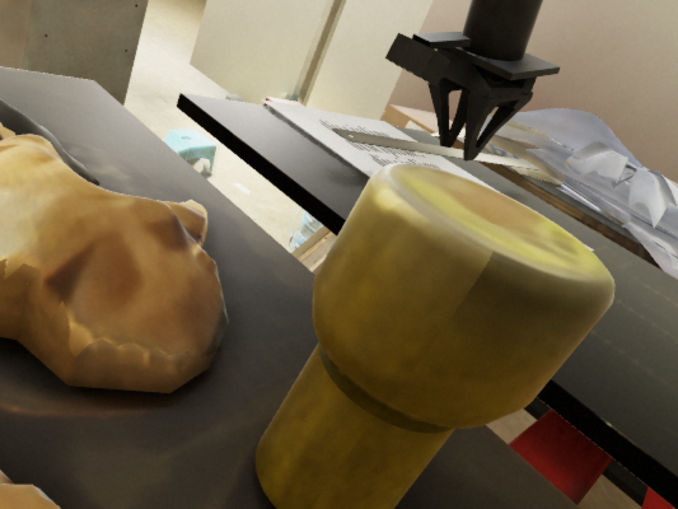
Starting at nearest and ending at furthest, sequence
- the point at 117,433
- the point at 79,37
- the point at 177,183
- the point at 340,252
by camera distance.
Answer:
the point at 340,252, the point at 117,433, the point at 177,183, the point at 79,37

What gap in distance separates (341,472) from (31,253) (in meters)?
0.11

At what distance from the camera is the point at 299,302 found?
0.873 feet

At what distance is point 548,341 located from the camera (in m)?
0.12

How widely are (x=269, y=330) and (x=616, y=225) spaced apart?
65.2 centimetres

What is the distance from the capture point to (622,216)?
0.73 m

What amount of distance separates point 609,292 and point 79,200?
158mm

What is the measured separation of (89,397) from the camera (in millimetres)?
169

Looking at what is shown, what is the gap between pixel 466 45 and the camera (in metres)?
0.46

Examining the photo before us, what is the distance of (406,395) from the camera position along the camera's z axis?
129mm

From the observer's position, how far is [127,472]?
6.02 inches

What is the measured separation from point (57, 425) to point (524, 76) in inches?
17.00

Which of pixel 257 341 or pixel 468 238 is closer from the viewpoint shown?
pixel 468 238

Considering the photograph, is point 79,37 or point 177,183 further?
point 79,37

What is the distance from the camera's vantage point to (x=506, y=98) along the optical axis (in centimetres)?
49.3

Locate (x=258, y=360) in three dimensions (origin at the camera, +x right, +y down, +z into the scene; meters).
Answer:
(-0.031, 0.041, 0.217)

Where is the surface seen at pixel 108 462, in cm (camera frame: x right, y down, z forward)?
(-6.4, 5.8, 15.3)

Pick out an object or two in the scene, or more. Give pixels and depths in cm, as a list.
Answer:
- tan rag [89,248]: 17.5 cm
- silver metal ruler [442,150]: 54.0 cm
- yellow container [500,304]: 11.8 cm
